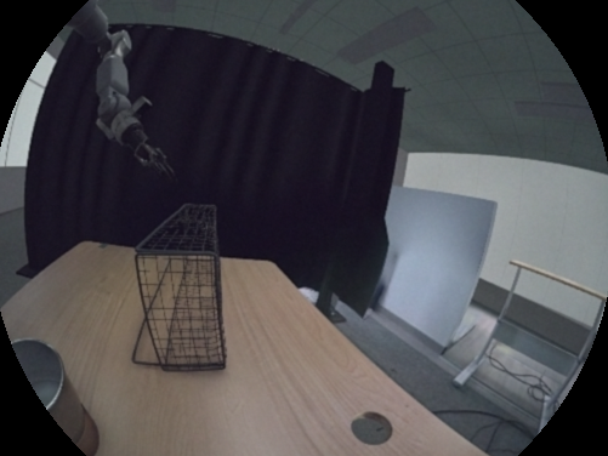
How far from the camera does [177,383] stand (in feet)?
0.531

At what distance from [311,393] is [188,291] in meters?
0.287

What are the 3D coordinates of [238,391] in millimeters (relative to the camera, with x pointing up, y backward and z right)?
(-180, -182, -72)

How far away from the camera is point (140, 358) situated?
0.558 ft

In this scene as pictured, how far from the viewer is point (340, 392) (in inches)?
8.19

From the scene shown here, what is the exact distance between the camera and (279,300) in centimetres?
42.7

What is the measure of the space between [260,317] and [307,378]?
0.495 ft

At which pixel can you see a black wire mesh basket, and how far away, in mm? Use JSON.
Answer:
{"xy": [217, 284], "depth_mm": 181}

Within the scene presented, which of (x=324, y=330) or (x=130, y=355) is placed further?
(x=324, y=330)

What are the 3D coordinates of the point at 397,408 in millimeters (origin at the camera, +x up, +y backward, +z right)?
(-220, -181, 115)

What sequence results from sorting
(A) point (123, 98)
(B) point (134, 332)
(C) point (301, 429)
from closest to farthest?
(C) point (301, 429)
(B) point (134, 332)
(A) point (123, 98)

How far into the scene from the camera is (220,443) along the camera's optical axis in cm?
11.1

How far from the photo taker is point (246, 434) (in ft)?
0.423

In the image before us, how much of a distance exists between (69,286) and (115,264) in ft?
0.465

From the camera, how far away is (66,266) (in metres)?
0.246

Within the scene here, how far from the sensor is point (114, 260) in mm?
363

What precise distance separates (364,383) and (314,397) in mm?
75

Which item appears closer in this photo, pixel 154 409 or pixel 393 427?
pixel 154 409
